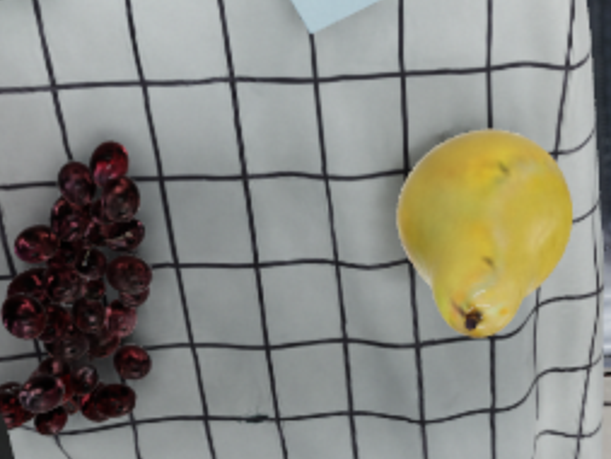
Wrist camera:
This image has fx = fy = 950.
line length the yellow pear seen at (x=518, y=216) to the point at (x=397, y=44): 9.0 centimeters
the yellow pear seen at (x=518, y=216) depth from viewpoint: 36.5 centimeters
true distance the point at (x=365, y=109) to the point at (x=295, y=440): 19.9 centimeters
